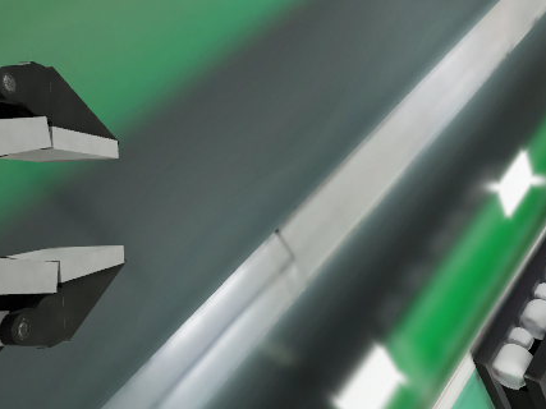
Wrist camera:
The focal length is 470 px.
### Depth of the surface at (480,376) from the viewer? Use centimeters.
75.0 centimeters, roughly.

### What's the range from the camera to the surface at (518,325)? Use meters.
The camera is 0.760 meters from the surface at (518,325).

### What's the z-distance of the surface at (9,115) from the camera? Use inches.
Close to 4.9 inches.

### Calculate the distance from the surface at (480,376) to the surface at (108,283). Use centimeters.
Estimated: 75.8 centimeters.

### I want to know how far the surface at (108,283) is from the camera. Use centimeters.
15.1 centimeters from the camera.

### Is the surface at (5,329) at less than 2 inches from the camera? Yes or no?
No.

